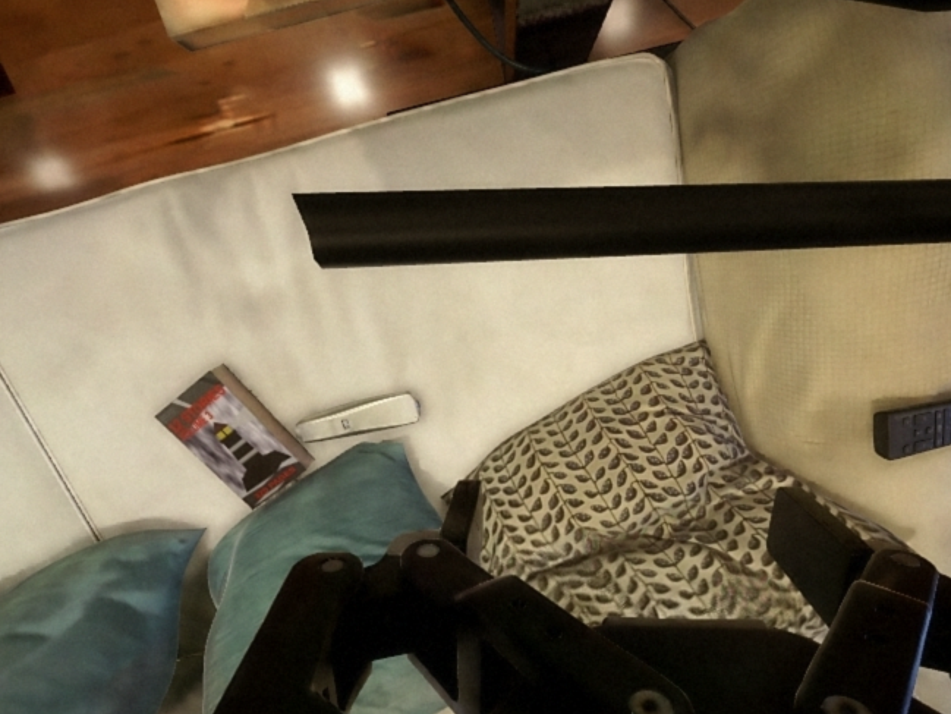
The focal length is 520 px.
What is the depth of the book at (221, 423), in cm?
64.8
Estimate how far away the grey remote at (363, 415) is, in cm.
68.5
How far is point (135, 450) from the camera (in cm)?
72.3
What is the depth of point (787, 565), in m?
0.14
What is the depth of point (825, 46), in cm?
46.0
